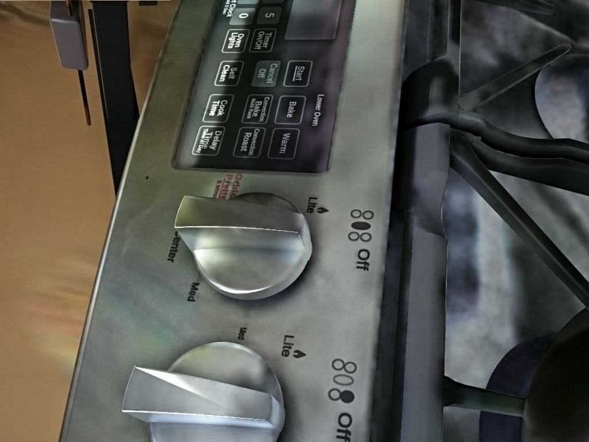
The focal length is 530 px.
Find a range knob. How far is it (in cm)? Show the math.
Position in the image: (236, 263)
Edge pixels: (189, 248), (311, 243)
Apparent span = sqrt((311 - 189)^2 + (248 - 243)^2) = 122 px
Real span: about 5.5 cm
Depth = focal length * real span / apparent span = 530 * 5.5 / 122 = 23.9 cm
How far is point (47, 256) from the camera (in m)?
1.14
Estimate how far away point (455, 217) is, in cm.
33.7
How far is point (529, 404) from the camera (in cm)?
19.8
